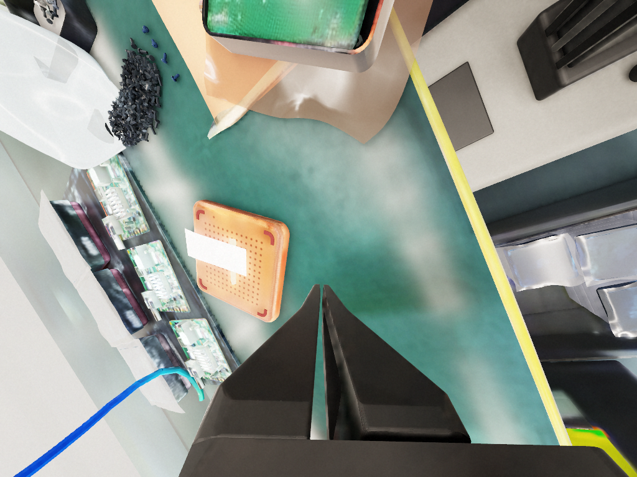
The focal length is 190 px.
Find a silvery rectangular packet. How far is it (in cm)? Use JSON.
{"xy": [542, 261], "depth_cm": 55.5}
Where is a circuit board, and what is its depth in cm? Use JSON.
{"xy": [130, 223], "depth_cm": 28.6}
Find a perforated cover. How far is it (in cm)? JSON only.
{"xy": [254, 272], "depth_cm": 21.0}
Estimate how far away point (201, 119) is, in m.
0.199
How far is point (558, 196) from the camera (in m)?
0.635
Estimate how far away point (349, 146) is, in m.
0.152
